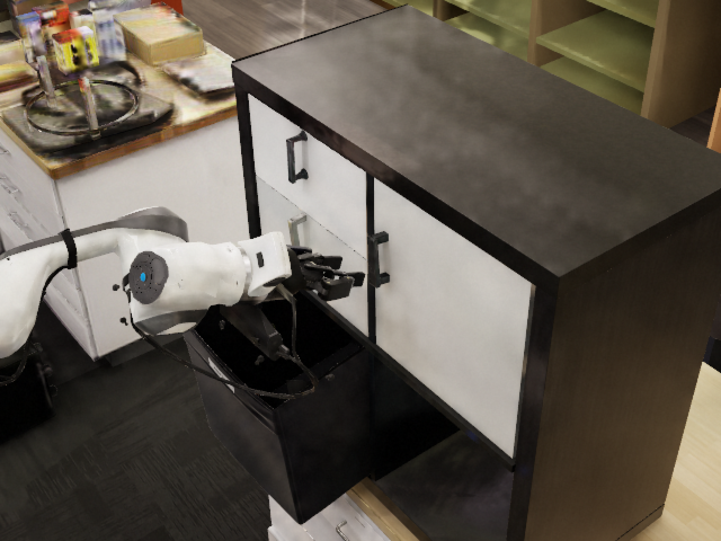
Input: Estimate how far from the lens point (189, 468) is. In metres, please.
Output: 3.10
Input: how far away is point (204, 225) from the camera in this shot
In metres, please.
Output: 3.38
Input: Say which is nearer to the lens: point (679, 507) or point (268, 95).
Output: point (268, 95)
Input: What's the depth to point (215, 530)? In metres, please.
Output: 2.91
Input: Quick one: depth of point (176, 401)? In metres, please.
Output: 3.34
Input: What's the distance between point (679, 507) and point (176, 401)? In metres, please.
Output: 1.90
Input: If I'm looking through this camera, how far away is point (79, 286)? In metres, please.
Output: 3.20
